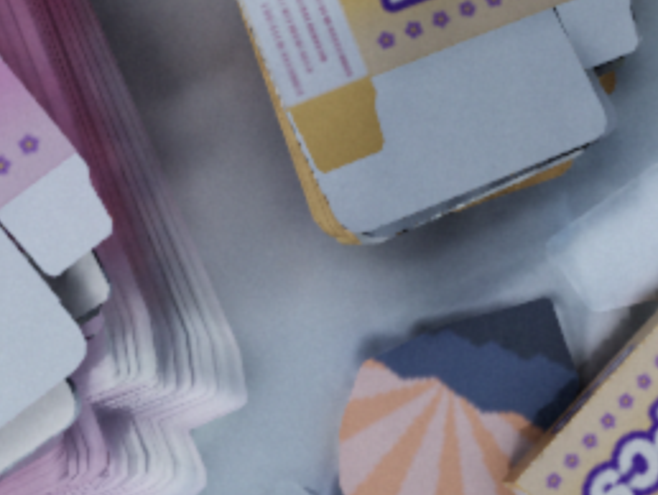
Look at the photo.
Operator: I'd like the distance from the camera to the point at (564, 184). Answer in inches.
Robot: 13.8
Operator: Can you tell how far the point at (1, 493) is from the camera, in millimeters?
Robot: 282
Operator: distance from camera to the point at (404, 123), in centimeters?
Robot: 30.5
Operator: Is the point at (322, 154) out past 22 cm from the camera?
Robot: yes
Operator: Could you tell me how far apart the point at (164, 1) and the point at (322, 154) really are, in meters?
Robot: 0.062
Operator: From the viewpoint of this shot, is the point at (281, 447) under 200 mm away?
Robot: no
